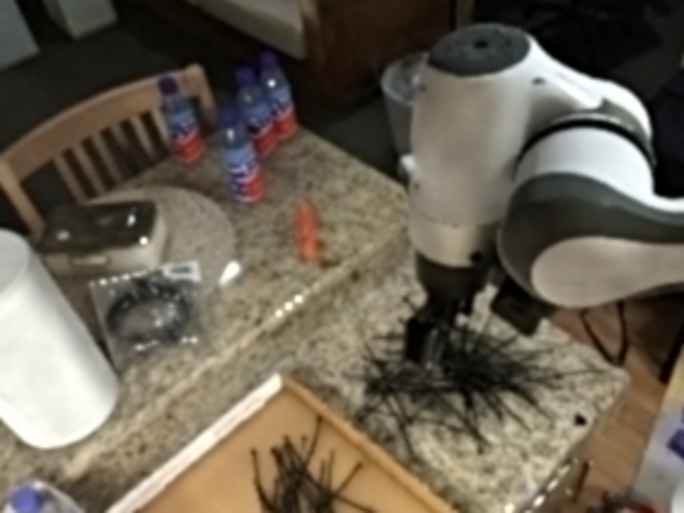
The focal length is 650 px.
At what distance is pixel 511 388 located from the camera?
1062mm

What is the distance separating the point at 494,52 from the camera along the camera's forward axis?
43.2 centimetres

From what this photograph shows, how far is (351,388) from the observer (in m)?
1.102

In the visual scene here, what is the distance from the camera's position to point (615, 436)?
6.114ft

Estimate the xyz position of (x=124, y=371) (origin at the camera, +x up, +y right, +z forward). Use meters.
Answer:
(-0.182, -0.326, 1.038)

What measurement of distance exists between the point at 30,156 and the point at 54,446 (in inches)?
24.83

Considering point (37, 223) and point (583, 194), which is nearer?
point (583, 194)

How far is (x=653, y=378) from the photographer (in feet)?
6.519

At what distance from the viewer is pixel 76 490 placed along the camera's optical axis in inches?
38.21

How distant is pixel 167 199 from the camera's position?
1315 millimetres

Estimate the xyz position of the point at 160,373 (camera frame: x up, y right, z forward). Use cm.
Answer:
(-18.4, -27.0, 102.7)

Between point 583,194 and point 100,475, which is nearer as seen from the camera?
point 583,194

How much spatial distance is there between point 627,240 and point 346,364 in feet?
2.647

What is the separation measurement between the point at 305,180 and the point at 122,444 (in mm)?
601

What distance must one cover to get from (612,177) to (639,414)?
1.781 meters

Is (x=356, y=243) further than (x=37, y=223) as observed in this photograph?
No

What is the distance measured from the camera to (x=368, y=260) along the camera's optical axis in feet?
3.961
